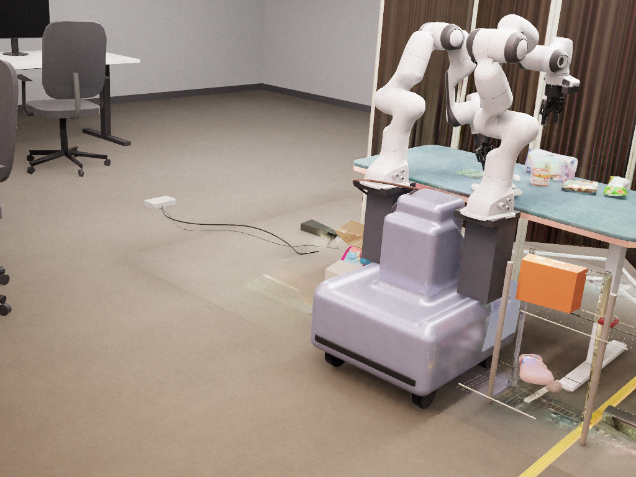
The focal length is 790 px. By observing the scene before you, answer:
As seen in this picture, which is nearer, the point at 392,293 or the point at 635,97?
the point at 392,293

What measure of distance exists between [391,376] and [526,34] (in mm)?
1332

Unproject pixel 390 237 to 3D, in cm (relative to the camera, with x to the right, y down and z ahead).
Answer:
(28.6, -0.4, 311.4)

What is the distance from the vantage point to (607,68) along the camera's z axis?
3.91 m

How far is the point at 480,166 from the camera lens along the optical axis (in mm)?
3799

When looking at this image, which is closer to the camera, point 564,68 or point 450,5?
point 564,68

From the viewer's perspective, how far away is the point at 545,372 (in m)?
3.00

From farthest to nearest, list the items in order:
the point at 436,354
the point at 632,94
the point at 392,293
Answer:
the point at 632,94, the point at 392,293, the point at 436,354

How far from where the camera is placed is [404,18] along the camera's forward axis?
415.8 centimetres

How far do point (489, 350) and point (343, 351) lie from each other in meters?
0.61

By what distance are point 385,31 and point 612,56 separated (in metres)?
1.15

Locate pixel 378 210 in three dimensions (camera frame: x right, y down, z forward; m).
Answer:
(0.257, -0.120, 3.339)

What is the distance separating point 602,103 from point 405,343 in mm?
1877

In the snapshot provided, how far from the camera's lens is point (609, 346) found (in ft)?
11.86

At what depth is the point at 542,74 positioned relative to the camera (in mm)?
3922

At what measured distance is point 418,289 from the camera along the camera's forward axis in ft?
10.09

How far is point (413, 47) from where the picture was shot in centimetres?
316.6
